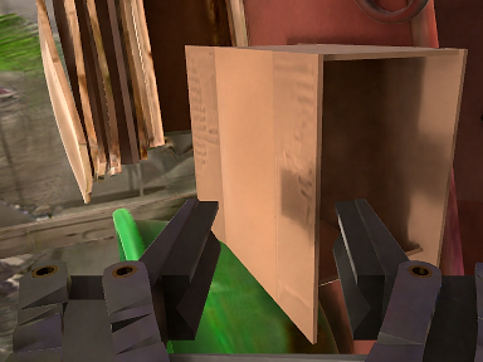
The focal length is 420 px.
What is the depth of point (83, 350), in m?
0.106
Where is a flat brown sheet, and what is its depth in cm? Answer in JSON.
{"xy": [58, 103], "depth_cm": 40.0}
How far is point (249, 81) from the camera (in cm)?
21.1
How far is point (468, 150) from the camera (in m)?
0.633
